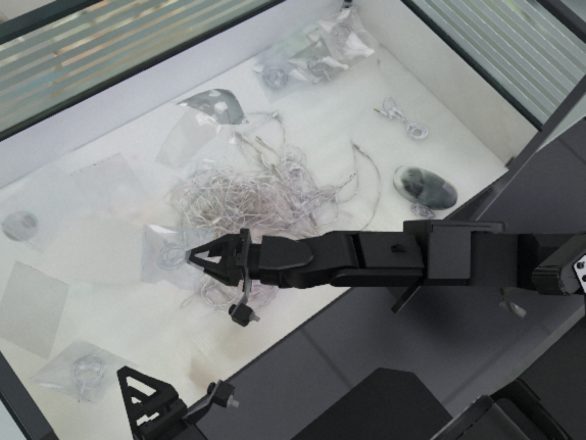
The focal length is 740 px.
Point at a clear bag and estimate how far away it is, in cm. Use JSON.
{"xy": [29, 297], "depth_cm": 119.5}
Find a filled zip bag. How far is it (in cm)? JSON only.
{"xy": [169, 255], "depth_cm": 114.9}
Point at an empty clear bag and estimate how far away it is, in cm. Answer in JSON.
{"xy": [102, 178], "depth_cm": 131.9}
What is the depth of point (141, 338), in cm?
119.6
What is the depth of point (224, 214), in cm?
130.5
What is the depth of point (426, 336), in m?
2.112
